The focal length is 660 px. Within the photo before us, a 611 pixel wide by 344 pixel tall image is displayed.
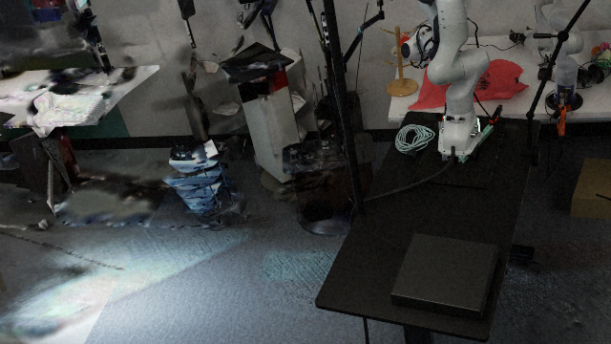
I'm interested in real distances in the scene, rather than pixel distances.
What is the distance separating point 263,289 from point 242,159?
1186 millimetres

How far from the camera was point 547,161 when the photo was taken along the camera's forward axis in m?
3.902

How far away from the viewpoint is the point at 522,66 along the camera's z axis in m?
3.384

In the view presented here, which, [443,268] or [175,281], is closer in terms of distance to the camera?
[443,268]

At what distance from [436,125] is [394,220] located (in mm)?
618

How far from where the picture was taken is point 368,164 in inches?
140.42

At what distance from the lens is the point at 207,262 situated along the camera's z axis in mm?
3717

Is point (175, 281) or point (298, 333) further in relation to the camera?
point (175, 281)

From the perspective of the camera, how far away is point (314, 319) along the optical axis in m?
3.276

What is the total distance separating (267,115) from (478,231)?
1.523m

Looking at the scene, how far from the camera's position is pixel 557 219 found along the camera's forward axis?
3.528 m

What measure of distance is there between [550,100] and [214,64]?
6.456ft

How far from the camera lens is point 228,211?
390.2cm

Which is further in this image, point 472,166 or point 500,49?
point 500,49

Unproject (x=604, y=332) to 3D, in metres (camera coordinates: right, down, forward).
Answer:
(1.329, 0.710, 2.951)

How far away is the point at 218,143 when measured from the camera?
3759 mm

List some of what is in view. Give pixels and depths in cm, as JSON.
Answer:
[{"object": "wooden mug tree", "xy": [393, 87], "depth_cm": 340.7}]

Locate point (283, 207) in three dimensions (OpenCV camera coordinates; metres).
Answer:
(-0.134, 0.214, 3.971)
